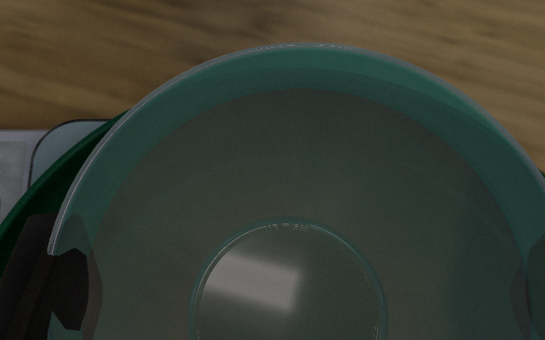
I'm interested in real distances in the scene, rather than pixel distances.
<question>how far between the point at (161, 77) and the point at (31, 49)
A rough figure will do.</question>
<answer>About 5 centimetres</answer>
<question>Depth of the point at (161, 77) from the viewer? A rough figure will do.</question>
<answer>About 22 centimetres</answer>
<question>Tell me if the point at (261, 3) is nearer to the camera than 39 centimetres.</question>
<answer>Yes</answer>
